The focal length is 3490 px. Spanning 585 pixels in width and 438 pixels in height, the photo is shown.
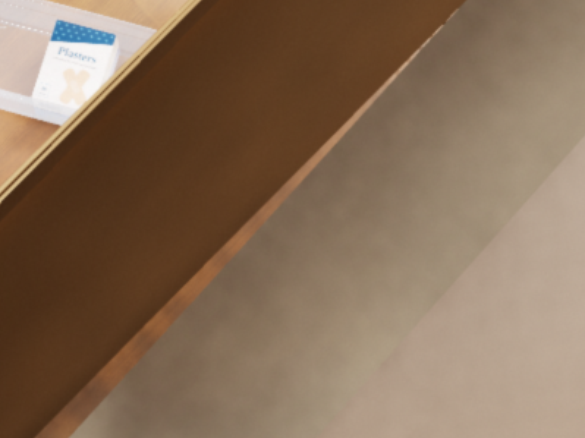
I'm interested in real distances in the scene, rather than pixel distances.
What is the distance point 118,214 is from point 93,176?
16.1 cm

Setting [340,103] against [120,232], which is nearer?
[120,232]

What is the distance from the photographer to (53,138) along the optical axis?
362.1 centimetres

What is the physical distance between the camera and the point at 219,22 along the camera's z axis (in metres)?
3.77

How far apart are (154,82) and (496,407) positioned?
1.44 m

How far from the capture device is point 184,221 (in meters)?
4.16

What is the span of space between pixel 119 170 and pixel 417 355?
129.8cm

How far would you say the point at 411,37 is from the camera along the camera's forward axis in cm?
435.7

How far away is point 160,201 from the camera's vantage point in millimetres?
4034

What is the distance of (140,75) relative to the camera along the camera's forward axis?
3.64 meters

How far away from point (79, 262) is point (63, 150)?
36.9 centimetres

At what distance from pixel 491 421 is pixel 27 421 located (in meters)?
1.02

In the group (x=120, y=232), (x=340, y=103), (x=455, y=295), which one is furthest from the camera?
(x=455, y=295)

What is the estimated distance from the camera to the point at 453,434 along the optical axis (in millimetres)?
5033

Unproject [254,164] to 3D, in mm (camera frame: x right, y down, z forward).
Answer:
(-46, -65, 4217)

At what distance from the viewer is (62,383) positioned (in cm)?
422.1

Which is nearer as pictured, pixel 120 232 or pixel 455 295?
pixel 120 232

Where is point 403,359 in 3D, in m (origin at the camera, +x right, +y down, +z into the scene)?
(0.161, 0.204, 5.065)

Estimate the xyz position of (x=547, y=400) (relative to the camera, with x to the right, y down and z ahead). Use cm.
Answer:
(36.8, 26.2, 504.4)

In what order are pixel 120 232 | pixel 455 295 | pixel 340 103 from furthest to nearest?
pixel 455 295 → pixel 340 103 → pixel 120 232

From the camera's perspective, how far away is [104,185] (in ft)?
12.61

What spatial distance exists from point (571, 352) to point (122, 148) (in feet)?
4.64
